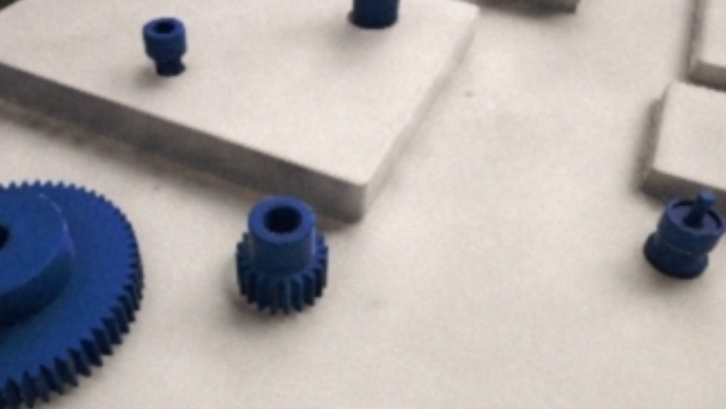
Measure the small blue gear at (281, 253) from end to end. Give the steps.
Actual span ≈ 2.6 cm
Edge pixels: (281, 197), (281, 310)
Span in the image = 310 - 197 = 113 px
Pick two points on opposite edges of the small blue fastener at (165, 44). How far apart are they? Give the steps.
Actual span ≈ 1.7 cm
Edge pixels: (165, 18), (165, 75)
Span in the image = 75 - 18 = 57 px
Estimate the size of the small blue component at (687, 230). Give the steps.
Actual span ≈ 2.3 cm
Edge pixels: (665, 274), (708, 192)
Span in the image = √((708 - 665)² + (274 - 192)²) = 93 px
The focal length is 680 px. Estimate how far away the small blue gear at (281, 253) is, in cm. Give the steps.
Depth = focal length · actual span / span in the image = 680 · 2.6 / 113 = 15.6 cm
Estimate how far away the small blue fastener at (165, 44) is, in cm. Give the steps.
Depth = focal length · actual span / span in the image = 680 · 1.7 / 57 = 20.3 cm
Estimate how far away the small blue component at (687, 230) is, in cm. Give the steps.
Depth = focal length · actual span / span in the image = 680 · 2.3 / 93 = 16.8 cm
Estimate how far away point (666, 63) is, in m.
0.24
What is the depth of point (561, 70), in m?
0.23
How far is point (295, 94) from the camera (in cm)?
20.1
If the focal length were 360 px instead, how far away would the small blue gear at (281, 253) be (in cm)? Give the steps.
Depth = focal length · actual span / span in the image = 360 · 2.6 / 113 = 8.3 cm
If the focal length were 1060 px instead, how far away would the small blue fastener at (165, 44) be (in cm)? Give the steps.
Depth = focal length · actual span / span in the image = 1060 · 1.7 / 57 = 31.6 cm
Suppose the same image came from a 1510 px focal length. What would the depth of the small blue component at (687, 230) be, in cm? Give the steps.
Depth = focal length · actual span / span in the image = 1510 · 2.3 / 93 = 37.3 cm
